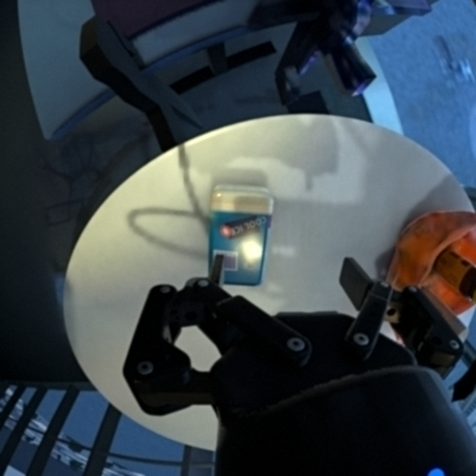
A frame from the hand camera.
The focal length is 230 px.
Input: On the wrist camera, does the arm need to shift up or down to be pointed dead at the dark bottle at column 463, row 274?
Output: down
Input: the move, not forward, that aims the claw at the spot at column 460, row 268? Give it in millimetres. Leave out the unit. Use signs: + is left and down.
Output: (-278, +42)
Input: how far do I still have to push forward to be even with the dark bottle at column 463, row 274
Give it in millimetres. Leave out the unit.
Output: 32
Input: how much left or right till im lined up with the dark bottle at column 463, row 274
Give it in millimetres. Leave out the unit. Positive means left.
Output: -275
